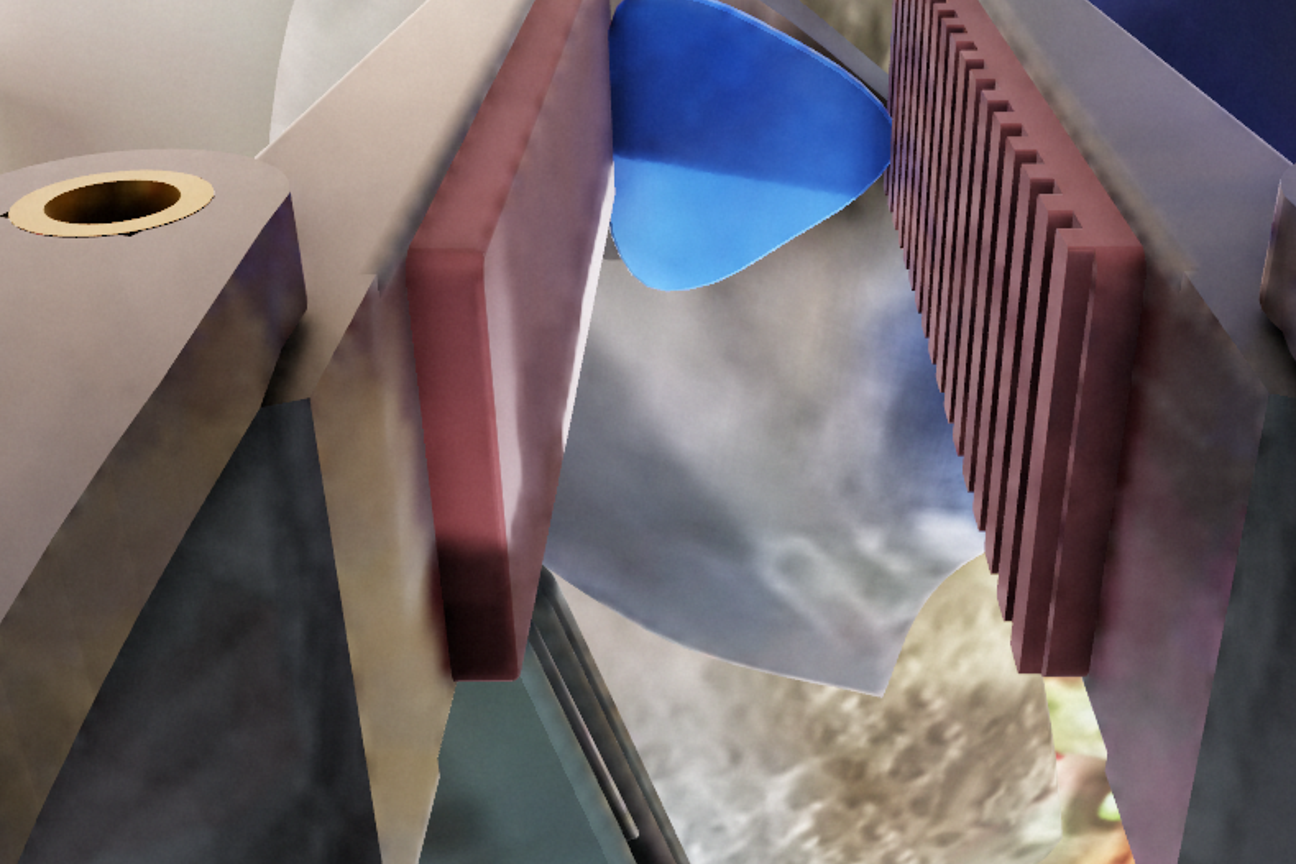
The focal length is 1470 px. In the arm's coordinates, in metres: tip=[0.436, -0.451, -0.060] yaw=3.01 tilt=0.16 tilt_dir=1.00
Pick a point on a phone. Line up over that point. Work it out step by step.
Phone: pixel (551, 592)
Where the gripper would land: (753, 51)
Offset right in the image ≈ -0.020 m
Offset up in the image ≈ -0.059 m
Image right, in the arm's axes = (cos(yaw), sin(yaw)) = (cos(3.01), sin(3.01)) = (-0.991, 0.131)
Image up, in the arm's axes = (-sin(yaw), cos(yaw)) = (-0.131, -0.991)
Move = offset right · image right + offset up · image up = -0.020 · (-0.991, 0.131) + (-0.059) · (-0.131, -0.991) = (0.028, 0.056) m
New position = tip + move = (0.436, -0.451) + (0.028, 0.056) = (0.464, -0.395) m
Length of the move = √(0.028² + 0.056²) = 0.063 m
Lined up before moving (within 0.02 m)? 0.063 ≥ 0.02, so no
